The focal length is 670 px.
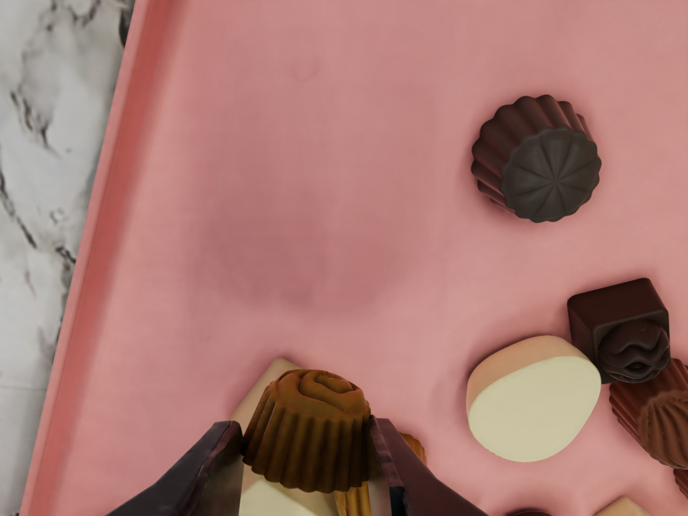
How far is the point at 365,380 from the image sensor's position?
0.190m

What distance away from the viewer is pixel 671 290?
181mm

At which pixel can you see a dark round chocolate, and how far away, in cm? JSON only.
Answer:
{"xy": [541, 141], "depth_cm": 14.3}

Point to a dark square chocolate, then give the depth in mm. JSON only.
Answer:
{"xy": [628, 327], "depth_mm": 167}

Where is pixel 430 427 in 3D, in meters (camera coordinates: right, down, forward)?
(0.026, 0.050, 0.199)

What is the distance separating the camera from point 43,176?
0.529 ft

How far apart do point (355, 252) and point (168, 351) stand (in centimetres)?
5.8

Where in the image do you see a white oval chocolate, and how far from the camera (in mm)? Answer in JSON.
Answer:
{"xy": [514, 398], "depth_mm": 175}

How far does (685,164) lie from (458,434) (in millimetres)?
97

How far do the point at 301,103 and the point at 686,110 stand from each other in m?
0.091

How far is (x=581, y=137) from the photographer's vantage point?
144mm

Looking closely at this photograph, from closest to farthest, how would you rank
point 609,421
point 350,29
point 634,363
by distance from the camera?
point 350,29, point 634,363, point 609,421

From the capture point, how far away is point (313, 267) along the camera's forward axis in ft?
0.566

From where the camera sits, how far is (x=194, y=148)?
0.157 m

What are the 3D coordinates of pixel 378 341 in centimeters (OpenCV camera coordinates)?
(0.9, 2.3, 18.4)

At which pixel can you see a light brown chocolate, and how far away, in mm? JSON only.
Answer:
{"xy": [294, 416], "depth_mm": 134}

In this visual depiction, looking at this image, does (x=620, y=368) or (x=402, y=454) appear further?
(x=620, y=368)

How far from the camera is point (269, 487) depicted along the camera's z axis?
0.618ft

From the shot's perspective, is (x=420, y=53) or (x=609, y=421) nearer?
(x=420, y=53)

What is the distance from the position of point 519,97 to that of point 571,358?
2.60 inches

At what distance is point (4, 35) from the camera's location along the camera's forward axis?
5.76 inches
